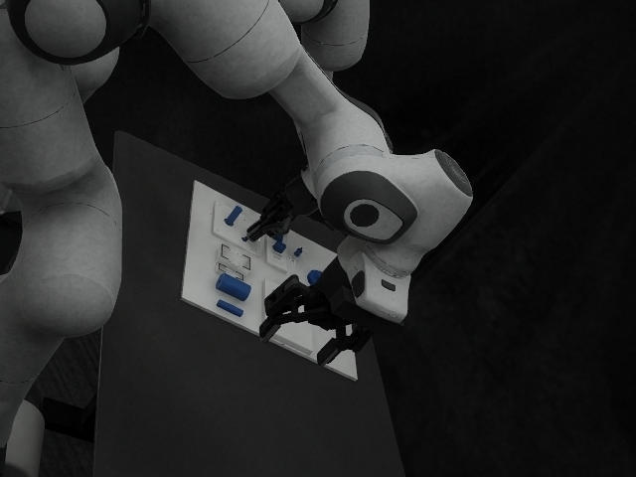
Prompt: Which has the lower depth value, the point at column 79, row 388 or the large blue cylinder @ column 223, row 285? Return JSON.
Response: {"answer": "large blue cylinder @ column 223, row 285"}

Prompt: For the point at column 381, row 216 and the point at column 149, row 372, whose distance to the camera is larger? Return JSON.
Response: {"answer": "point at column 149, row 372"}

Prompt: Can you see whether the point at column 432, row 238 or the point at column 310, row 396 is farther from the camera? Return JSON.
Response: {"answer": "point at column 310, row 396"}

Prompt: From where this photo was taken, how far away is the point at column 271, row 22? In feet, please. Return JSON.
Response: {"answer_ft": 3.0}

